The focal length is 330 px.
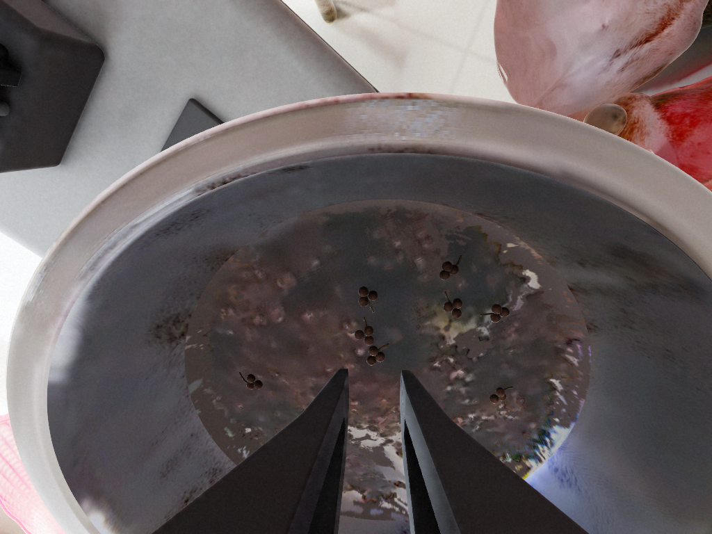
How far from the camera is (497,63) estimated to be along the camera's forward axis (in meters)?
0.473

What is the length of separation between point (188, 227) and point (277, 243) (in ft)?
0.163

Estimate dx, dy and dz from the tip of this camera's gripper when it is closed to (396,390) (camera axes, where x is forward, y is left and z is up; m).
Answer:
(0.060, -0.015, -0.024)

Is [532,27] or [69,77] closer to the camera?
[69,77]

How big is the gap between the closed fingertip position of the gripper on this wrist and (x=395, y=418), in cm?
8.6

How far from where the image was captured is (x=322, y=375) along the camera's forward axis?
168mm

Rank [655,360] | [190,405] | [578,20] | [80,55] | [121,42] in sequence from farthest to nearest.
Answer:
[578,20] > [121,42] > [80,55] > [190,405] > [655,360]

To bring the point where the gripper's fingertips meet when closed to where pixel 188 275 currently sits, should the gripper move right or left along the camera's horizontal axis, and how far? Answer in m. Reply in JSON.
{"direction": "left", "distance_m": 0.076}

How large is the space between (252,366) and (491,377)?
0.127 metres

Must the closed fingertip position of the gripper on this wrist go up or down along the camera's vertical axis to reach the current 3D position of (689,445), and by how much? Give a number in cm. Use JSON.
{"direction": "down", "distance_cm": 3.0}

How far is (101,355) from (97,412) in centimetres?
3.0

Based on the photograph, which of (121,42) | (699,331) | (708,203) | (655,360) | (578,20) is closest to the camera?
(708,203)

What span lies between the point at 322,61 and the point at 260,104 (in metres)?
0.083

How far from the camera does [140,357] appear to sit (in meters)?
0.148

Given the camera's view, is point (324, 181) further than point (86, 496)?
No

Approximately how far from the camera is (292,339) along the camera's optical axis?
0.164 metres

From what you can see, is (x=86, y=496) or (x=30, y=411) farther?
(x=86, y=496)

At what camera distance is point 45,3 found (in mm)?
345

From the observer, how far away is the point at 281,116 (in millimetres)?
74

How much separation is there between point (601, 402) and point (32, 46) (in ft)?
1.623

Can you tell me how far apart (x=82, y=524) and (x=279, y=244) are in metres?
0.143

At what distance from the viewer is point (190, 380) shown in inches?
6.95

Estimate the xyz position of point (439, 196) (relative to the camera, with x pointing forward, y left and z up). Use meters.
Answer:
(0.125, -0.031, 0.026)

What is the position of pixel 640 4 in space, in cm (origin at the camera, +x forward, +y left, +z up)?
(39.7, -33.9, 31.2)

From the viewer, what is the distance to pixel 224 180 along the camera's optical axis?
0.082 m

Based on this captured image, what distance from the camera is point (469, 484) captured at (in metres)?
0.052

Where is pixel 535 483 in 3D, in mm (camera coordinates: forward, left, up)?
(188, -101, -122)
